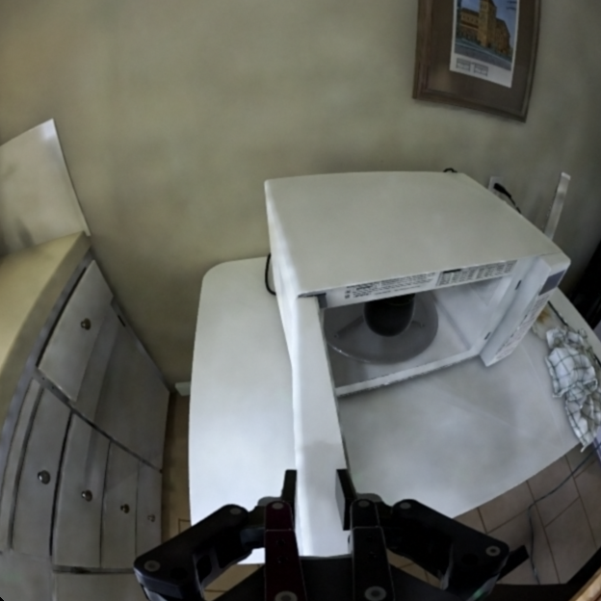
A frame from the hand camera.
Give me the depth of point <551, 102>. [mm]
608 mm
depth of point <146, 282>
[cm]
88 cm
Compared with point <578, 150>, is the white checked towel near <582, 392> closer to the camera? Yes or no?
yes
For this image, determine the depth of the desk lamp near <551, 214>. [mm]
621 mm
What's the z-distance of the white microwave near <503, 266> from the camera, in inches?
15 in
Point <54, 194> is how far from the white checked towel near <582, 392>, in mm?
1493 mm
